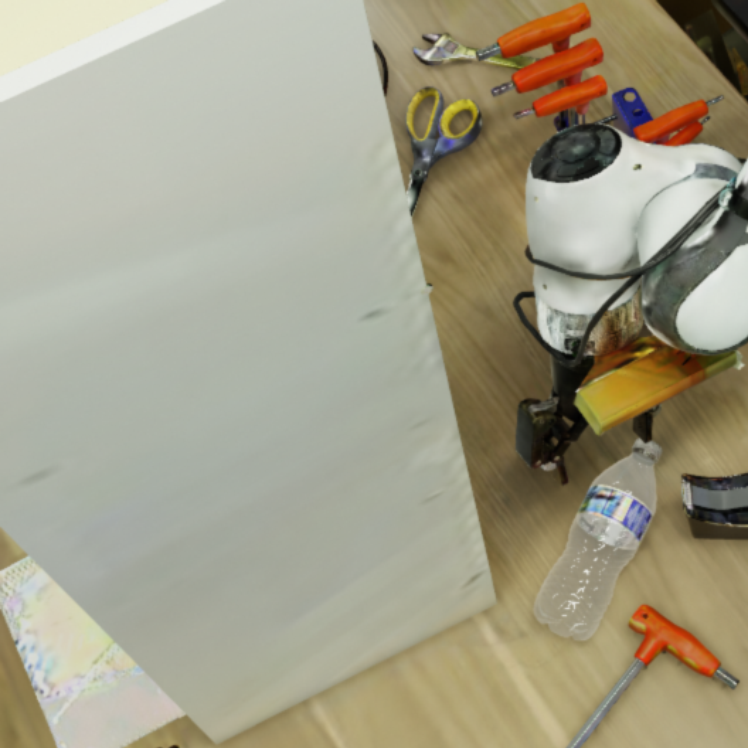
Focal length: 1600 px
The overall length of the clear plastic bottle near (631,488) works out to 0.2 m.
